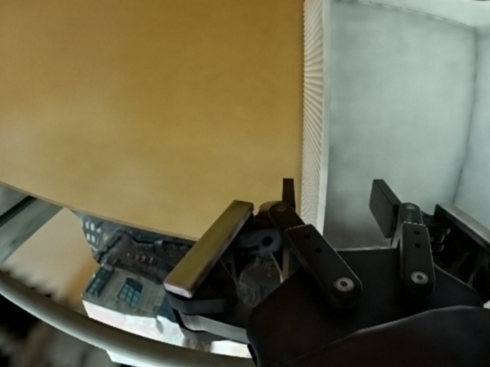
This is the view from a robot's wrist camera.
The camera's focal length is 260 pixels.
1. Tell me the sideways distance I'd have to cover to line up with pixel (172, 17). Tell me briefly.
Approximately 17.2 cm left.
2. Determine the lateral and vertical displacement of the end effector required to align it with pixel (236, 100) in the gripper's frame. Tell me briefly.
The gripper should go 9.3 cm left and 4.1 cm up.
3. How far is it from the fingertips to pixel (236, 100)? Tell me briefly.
19.2 cm in a straight line.
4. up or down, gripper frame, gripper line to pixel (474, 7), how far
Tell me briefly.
I'd say 18.0 cm up.
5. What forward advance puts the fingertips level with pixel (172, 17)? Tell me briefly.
Looks like 15.7 cm.
